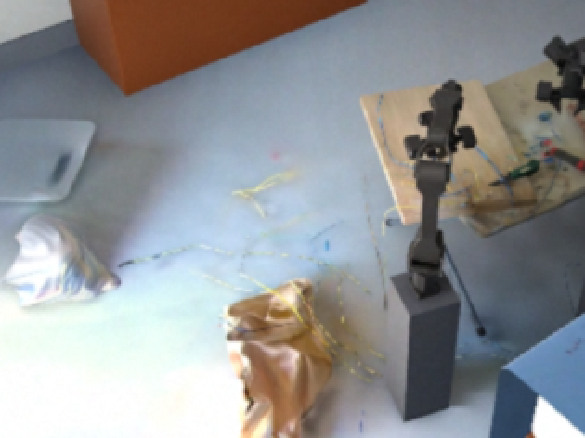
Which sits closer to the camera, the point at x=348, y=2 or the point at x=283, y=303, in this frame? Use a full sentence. Between the point at x=348, y=2 and the point at x=283, y=303, the one that comes first in depth is the point at x=283, y=303.
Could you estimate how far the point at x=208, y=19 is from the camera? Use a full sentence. From the lens, the point at x=208, y=19 is about 12.6 ft away.
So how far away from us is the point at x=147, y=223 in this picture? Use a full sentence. The depth of the point at x=147, y=223 is 10.8 ft.
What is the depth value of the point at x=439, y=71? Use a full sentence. The estimated depth of the point at x=439, y=71 from the camera is 12.6 ft.
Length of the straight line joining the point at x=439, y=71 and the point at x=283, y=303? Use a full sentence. The segment joining the point at x=439, y=71 and the point at x=283, y=303 has a length of 4.8 ft.
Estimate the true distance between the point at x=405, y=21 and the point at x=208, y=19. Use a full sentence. As the crow flies, the point at x=405, y=21 to the point at x=208, y=19 is 2.9 ft.
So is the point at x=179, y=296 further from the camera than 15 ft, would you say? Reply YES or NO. NO.
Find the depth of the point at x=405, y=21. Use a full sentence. The point at x=405, y=21 is at a depth of 13.6 ft.
